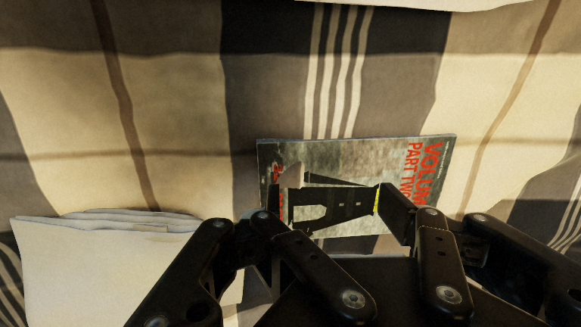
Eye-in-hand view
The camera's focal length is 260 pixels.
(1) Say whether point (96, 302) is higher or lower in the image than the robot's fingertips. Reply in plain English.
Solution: Point (96, 302) is lower in the image.
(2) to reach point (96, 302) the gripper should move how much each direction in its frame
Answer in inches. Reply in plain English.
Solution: 8.4 inches to the left, 5.6 inches down and 2.4 inches forward to get there.
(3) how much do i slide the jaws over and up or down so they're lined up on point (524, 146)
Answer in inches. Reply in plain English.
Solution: Go 8.0 inches to the right and 0.3 inches up.
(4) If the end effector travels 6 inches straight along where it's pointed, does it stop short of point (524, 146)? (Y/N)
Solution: N
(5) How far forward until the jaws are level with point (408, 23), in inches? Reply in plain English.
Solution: Approx. 2.1 inches.
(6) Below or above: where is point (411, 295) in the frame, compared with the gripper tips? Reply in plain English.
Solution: Point (411, 295) appears below the gripper tips in the frame.
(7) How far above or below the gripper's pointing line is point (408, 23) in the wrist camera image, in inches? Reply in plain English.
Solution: Move 4.2 inches up.
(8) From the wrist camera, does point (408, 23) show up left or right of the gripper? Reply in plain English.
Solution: It's right for point (408, 23).
